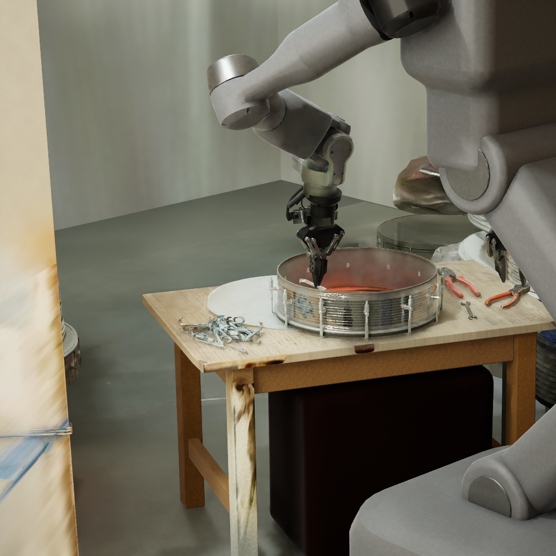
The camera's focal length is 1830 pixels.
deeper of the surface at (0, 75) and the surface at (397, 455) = The surface at (397, 455)
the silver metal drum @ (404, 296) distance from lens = 3.44m
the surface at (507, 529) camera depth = 3.08m
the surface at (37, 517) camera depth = 3.26m
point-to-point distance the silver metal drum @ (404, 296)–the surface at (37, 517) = 0.79m
